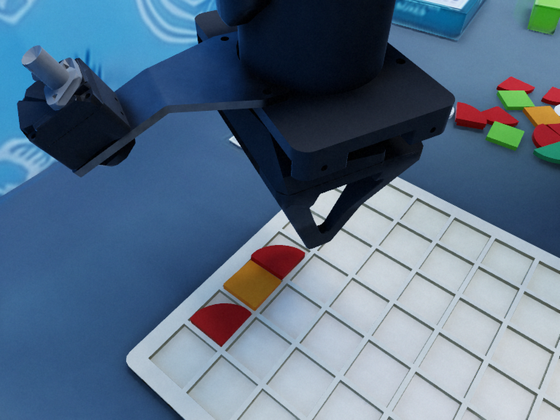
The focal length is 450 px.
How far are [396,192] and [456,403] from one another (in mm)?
149

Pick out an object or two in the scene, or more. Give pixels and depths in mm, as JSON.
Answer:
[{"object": "green square tile", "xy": [500, 133], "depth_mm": 375}, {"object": "red quarter circle tile", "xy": [289, 255], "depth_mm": 284}, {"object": "yellow-orange square tile", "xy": [251, 289], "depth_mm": 266}]

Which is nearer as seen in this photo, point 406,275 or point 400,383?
point 400,383

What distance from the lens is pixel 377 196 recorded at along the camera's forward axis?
0.326m

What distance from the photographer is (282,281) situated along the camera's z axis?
0.902 ft

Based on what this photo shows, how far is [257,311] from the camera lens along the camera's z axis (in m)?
0.260

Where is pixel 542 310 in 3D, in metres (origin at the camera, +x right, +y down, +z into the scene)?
(0.156, 0.060, 0.267)

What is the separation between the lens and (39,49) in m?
0.131

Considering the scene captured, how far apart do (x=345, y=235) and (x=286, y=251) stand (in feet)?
0.145

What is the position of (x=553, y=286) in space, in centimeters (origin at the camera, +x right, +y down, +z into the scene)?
(16.9, 4.7, 27.8)

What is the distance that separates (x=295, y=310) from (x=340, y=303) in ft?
0.089

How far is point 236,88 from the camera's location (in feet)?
0.515

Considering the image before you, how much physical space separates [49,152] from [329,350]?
17.4 centimetres

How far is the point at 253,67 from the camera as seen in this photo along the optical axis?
163 mm

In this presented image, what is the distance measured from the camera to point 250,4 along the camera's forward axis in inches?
5.37

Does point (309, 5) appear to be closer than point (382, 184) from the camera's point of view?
Yes

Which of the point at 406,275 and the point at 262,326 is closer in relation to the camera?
the point at 262,326

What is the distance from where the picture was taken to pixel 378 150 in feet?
0.571
